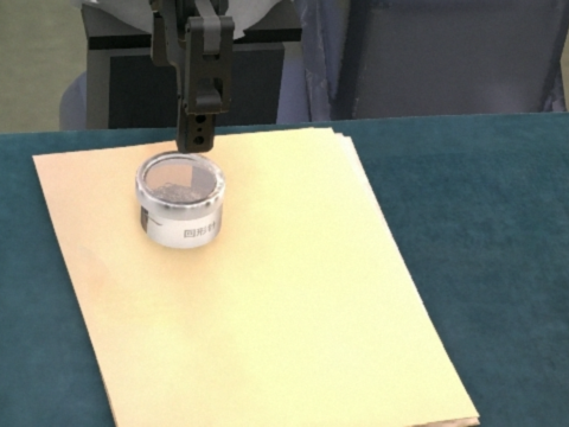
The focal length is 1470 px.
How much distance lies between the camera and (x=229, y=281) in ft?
3.106

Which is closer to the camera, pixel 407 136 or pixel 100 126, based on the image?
pixel 407 136

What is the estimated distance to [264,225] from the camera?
99.1cm

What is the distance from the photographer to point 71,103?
1693mm

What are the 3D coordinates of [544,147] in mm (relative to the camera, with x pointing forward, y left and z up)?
(1102, -195, 49)

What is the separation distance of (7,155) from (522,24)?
484 mm

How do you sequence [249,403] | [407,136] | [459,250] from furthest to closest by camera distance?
[407,136] > [459,250] > [249,403]

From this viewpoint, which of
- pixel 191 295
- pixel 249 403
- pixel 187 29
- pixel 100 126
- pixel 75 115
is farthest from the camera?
pixel 75 115

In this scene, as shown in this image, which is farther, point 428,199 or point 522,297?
point 428,199

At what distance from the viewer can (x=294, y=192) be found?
3.351ft

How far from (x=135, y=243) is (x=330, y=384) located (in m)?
0.172

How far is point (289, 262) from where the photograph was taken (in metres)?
0.965

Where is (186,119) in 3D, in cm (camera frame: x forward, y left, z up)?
(86.7, 5.8, 5.6)

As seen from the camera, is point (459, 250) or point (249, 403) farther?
point (459, 250)

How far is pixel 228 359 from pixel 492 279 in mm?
201

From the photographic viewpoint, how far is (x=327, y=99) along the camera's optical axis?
1.318 meters

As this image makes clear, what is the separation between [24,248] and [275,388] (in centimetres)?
20.2

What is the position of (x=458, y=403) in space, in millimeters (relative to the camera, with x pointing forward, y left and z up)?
(880, -104, -114)

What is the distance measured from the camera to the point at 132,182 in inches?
39.94

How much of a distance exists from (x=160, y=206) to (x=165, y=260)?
0.038m

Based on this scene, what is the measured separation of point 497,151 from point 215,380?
0.327 metres

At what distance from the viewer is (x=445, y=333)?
3.079ft

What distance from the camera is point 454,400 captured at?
88.2 cm
